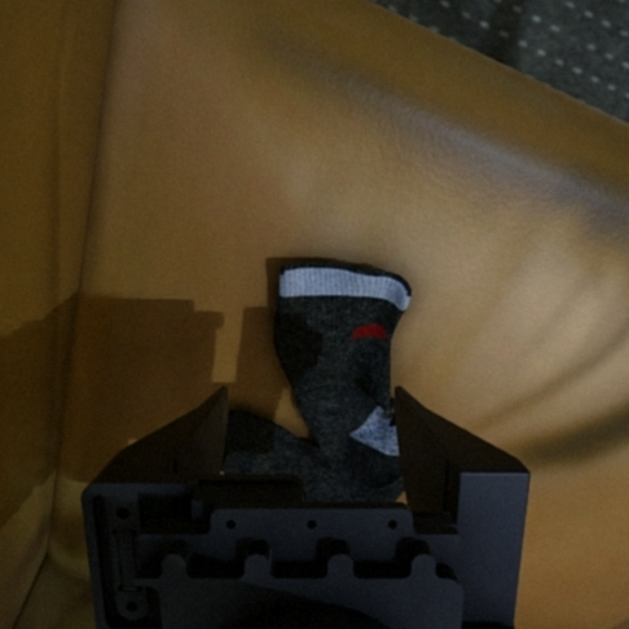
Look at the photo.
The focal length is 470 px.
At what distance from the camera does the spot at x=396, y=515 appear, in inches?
About 4.5 in.
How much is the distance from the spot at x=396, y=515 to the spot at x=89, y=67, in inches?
Estimated: 8.6 in.
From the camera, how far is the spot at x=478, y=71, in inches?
Approximately 9.1 in.
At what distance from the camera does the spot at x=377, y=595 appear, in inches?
Estimated at 4.4 in.
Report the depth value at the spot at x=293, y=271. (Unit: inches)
The spot at x=293, y=271 sits about 9.3 in away.
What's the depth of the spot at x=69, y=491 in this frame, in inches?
Estimated at 14.4 in.
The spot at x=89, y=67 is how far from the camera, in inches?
Around 8.2 in.
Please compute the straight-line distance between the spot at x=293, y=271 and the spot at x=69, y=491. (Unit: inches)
Looks like 10.9 in.
